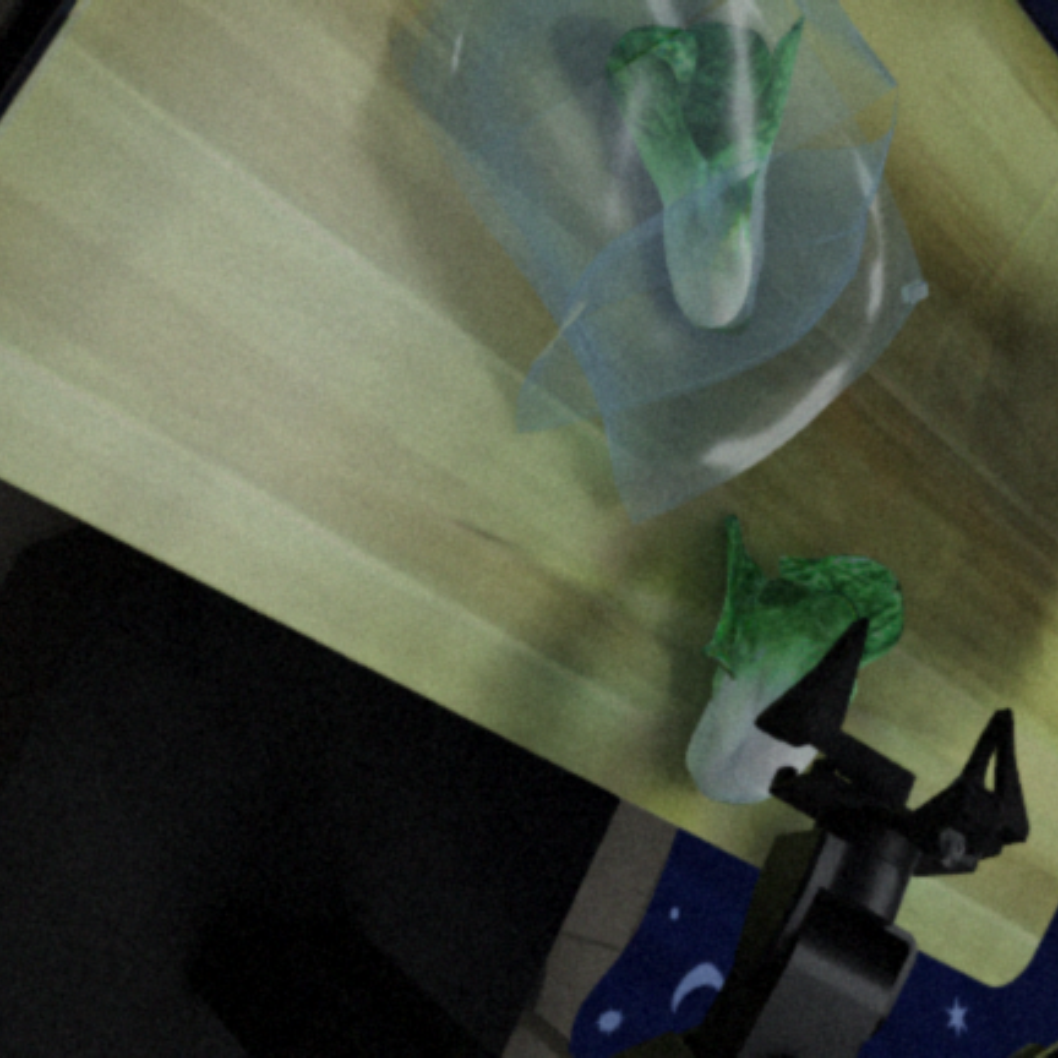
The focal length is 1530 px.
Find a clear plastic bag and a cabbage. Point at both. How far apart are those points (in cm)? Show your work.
Clear plastic bag: at (699, 150), depth: about 79.4 cm
Cabbage: at (723, 282), depth: about 87.2 cm
Offset across the image: about 5.7 cm
Depth offset = 87.2 - 79.4 = 7.8 cm
Distance = sqrt(offset across the image^2 + depth offset^2) = sqrt(5.7^2 + 7.8^2) = 9.7 cm
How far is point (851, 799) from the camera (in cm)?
78.0
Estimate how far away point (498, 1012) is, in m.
1.586
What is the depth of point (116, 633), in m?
1.258
